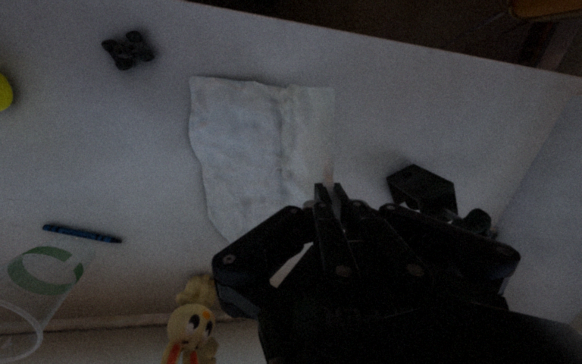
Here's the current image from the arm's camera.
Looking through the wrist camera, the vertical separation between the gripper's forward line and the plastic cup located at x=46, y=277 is 10.3 centimeters down.
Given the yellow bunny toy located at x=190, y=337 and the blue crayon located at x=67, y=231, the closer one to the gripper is the yellow bunny toy.
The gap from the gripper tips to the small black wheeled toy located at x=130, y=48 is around 23.4 centimeters.
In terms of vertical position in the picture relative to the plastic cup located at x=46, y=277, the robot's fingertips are further up.
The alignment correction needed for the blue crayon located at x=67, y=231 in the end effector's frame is 31.9 centimeters left and 8.6 centimeters down.
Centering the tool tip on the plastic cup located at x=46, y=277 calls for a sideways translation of 29.0 centimeters left.
